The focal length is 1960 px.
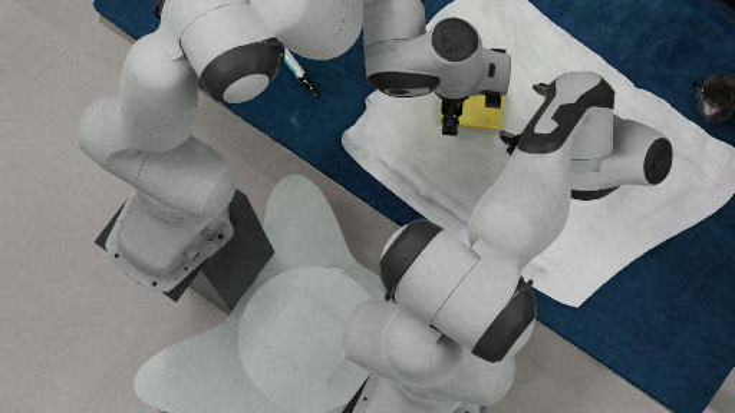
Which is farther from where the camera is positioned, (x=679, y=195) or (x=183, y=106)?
(x=679, y=195)

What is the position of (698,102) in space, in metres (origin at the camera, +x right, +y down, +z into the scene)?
(0.543, -0.171, 3.208)

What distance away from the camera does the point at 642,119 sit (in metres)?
3.243

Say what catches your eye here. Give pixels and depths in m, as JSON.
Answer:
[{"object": "metal cup", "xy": [708, 108], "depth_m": 3.177}]

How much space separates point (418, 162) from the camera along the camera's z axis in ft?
10.643

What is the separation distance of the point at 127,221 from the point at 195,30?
628 millimetres

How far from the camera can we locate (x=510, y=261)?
251.4 centimetres

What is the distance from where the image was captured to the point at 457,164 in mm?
3242

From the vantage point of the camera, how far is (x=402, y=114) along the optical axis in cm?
326.4

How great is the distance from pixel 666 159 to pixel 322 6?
1.820ft

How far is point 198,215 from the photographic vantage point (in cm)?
288.7

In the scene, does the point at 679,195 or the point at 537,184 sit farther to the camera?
the point at 679,195

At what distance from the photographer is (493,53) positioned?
303.8 cm

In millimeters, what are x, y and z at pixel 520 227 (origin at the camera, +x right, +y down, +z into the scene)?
(195, 27, 2501)

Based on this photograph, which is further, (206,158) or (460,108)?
(460,108)

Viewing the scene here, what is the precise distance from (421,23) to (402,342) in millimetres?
611

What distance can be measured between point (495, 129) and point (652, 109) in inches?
10.30

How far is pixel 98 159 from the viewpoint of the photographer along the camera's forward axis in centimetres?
290.6
